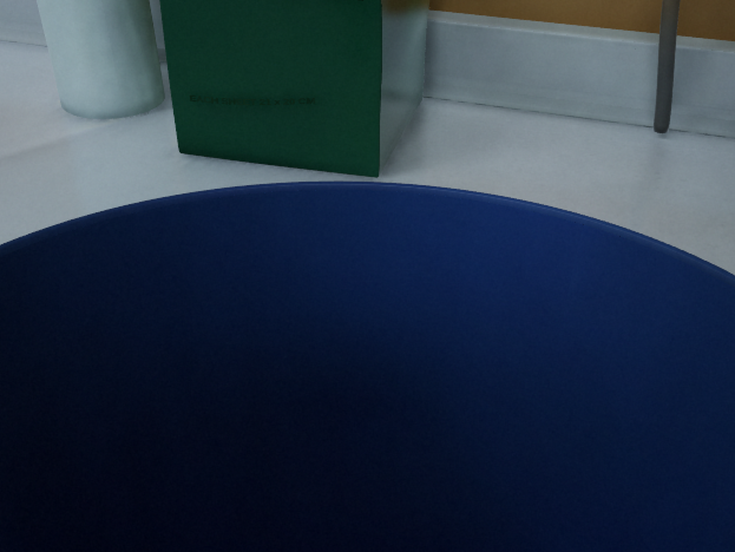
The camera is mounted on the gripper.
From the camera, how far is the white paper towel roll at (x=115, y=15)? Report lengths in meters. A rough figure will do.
0.50 m
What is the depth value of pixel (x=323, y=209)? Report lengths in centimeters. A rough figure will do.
10 cm
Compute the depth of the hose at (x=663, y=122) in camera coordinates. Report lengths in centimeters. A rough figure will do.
50 cm
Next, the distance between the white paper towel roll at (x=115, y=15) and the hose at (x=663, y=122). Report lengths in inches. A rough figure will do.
13 in
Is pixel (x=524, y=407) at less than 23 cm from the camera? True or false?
true
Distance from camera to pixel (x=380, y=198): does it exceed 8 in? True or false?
false
